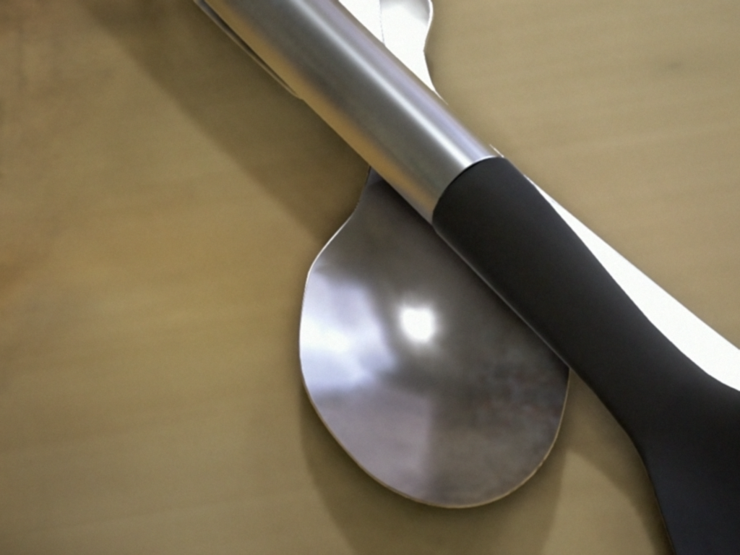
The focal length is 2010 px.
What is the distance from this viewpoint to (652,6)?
1.470 ft

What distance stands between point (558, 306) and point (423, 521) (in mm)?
49

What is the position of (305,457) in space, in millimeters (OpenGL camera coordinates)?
(-13, -35, -396)

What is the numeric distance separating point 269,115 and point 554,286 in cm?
9.5

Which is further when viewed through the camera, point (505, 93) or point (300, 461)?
point (505, 93)

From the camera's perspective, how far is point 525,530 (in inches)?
14.97

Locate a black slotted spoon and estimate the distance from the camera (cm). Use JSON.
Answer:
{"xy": [682, 437], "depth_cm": 37.4}

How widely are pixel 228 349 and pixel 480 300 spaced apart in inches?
2.09

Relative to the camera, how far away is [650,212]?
417mm

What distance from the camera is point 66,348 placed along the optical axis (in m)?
0.42

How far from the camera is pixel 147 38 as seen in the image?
0.47m

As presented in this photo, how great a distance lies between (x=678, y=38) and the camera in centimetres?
44.2

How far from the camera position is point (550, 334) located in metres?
0.38

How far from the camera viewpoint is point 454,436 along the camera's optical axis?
383 millimetres

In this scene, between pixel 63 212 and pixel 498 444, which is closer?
pixel 498 444

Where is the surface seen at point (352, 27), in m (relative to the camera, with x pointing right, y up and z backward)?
(-0.004, 0.052, -0.413)

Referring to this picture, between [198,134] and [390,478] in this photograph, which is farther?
[198,134]

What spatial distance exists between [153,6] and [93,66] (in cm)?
2.1
